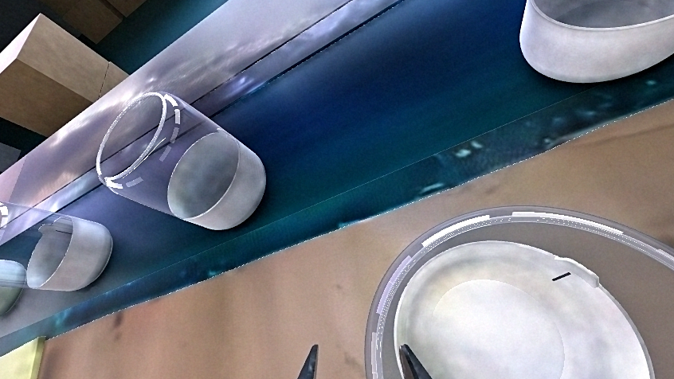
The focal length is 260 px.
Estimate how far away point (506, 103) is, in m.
0.355
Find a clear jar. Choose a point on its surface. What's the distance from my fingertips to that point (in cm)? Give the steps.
Where the fingertips would meet: pixel (359, 348), depth ≈ 12.7 cm
Clear jar: pixel (70, 251), depth ≈ 54.8 cm
Forward = object depth - fingertip depth = 54.8 - 12.7 = 42.1 cm
Right of the fingertips ≈ -57.4 cm
Down from the fingertips ≈ 1.0 cm
Distance = √(forward² + right² + down²) = √(42.1² + (-57.4)² + 1.0²) = 71.2 cm
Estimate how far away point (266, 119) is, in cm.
55.6
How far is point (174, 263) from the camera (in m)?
0.524
